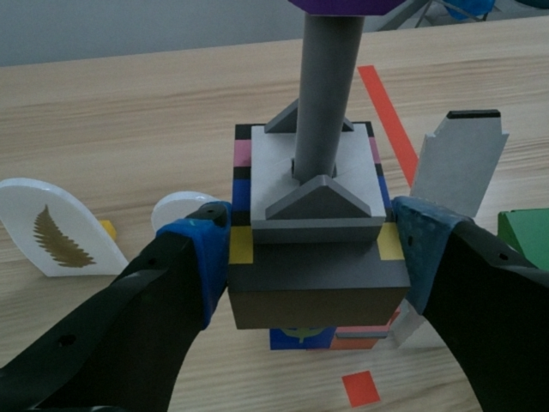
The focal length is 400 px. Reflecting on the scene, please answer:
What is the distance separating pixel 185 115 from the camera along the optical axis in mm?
411

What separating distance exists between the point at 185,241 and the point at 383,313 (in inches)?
2.27

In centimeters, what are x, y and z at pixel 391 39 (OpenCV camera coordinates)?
(14.4, -20.4, 48.9)

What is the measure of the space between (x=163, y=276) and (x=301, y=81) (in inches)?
1.82

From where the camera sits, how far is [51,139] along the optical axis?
390 mm

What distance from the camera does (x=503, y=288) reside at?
78mm

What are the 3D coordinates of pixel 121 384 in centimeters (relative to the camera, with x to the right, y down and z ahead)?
(-2.4, 2.9, 6.4)

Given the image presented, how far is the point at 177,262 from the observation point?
84 mm

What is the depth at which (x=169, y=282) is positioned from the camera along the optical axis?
0.08 meters

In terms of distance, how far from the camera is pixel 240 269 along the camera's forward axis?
98 millimetres

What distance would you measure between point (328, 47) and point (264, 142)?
0.04 metres

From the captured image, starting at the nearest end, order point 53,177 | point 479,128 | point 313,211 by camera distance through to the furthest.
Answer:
point 313,211
point 479,128
point 53,177

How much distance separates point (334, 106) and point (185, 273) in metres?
0.05

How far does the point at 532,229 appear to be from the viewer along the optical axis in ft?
0.81

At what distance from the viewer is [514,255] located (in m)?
0.08

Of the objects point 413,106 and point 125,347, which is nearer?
point 125,347

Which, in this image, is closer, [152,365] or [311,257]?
[152,365]
